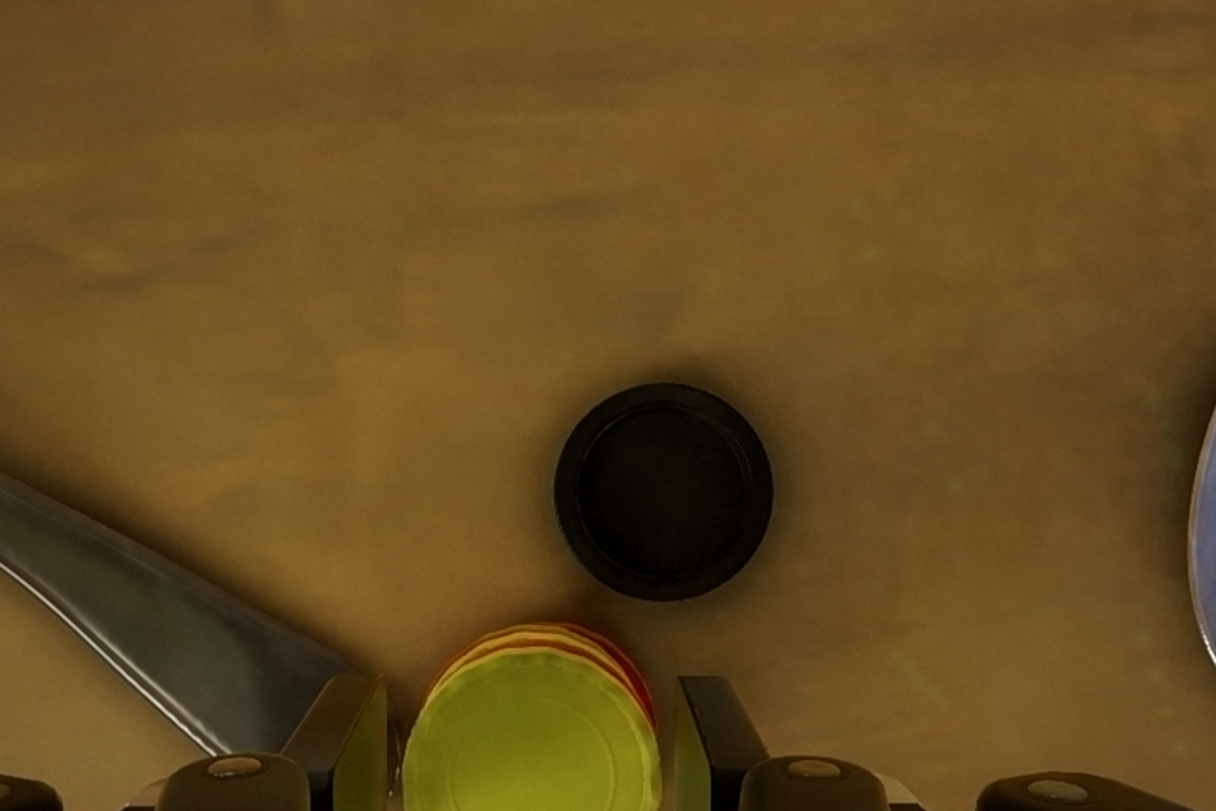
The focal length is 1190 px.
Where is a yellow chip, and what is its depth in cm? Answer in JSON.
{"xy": [578, 774], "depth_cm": 14.8}
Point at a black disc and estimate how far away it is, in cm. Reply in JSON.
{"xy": [694, 518], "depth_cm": 17.6}
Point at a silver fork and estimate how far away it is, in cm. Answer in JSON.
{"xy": [237, 678], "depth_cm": 17.8}
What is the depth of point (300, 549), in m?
0.181
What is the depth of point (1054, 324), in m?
0.179
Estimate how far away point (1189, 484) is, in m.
0.180
